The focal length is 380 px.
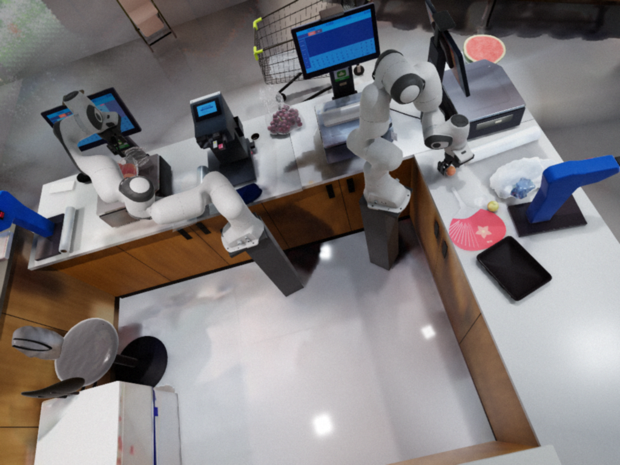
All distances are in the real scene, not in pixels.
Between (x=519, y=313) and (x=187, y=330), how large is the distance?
2.051 m

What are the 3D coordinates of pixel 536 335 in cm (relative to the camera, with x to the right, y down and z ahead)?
(86.0, 39.2, 143.7)

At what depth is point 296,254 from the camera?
2.708m

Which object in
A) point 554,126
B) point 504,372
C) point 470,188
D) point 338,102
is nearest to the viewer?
point 504,372

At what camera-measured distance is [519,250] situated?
158.1cm

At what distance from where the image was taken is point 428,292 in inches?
94.12

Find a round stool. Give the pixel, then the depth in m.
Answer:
(114,340), 2.101 m

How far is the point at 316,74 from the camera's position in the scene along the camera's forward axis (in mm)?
1853

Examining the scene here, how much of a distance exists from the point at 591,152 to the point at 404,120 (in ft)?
4.984

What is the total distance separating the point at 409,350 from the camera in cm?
225.9

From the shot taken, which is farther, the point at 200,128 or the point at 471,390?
the point at 471,390

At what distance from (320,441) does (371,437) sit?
11.32 inches

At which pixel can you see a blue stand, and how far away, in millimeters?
(563, 178), 1324 millimeters

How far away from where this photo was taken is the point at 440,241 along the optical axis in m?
1.931

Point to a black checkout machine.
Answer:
(357, 29)

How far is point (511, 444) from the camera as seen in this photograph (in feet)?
5.106

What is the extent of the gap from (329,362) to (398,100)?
1.645 m

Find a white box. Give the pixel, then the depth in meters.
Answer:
[140,393], 2.050 meters

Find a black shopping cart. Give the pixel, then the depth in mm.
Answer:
(280, 63), 2932 mm

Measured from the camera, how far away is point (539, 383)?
4.482 feet

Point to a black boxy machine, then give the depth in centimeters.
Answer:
[220,129], 176.3 centimeters

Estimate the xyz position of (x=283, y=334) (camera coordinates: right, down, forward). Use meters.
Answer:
(-0.175, 0.664, 2.466)

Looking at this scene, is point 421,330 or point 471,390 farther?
point 421,330
